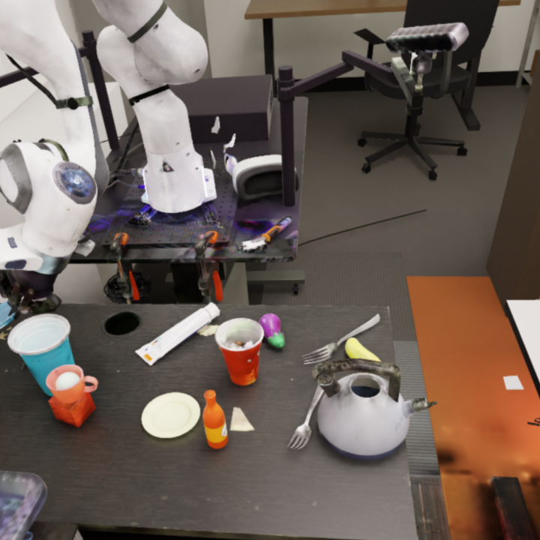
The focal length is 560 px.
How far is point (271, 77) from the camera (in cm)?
189.4
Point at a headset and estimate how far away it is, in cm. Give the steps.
Location: (247, 185)
Edges: (253, 157), (253, 199)
Size in pixels = 199 - 157 = 42 px
Physical size: about 10.6 cm
Depth = focal length * physical size / size in pixels = 560 * 10.6 / 42 = 141.3 cm
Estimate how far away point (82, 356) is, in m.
1.05
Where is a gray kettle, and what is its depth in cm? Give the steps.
Location: (373, 424)
Edges: (318, 364), (402, 442)
Size in pixels = sqrt((402 - 318)^2 + (442 - 364)^2) = 115 px
Physical size: about 17.2 cm
Depth = focal length * physical size / size in pixels = 560 * 17.2 / 115 = 83.8 cm
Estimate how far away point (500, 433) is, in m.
1.77
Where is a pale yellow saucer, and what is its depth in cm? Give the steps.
Location: (169, 421)
Edges: (142, 424), (199, 405)
Size in pixels = sqrt((199 - 142)^2 + (424 - 405)^2) = 60 px
Physical size: about 9.7 cm
Depth = focal length * physical size / size in pixels = 560 * 9.7 / 60 = 90.5 cm
